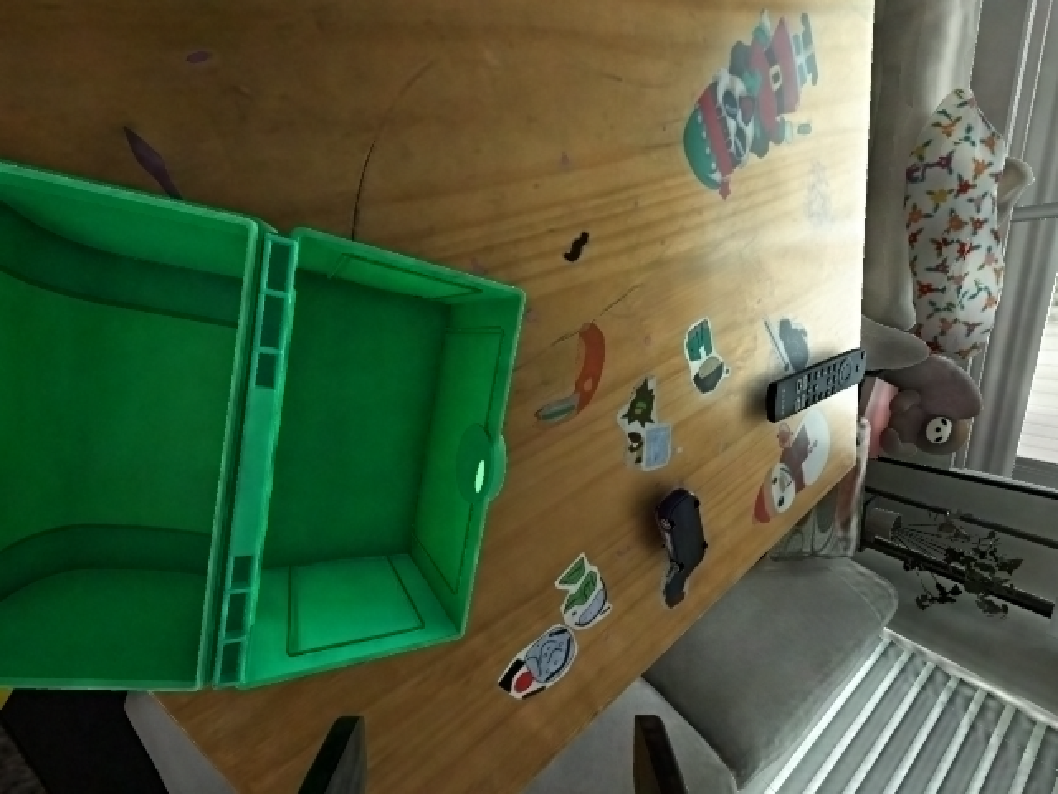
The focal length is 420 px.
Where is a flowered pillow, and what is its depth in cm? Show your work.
Position in the image: (966, 156)
Opposite edges: (952, 358), (956, 87)
Size in the image = sqrt((956 - 952)^2 + (358 - 87)^2) = 271 px
Real size: about 66.0 cm
Depth = focal length * real size / size in the image = 420 * 66.0 / 271 = 102.3 cm
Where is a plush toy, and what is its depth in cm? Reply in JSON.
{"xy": [903, 417], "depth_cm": 145.6}
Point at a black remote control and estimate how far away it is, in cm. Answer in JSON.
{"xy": [802, 382], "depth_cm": 37.1}
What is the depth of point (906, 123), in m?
1.072
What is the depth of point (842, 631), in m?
1.237
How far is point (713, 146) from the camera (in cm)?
27.8
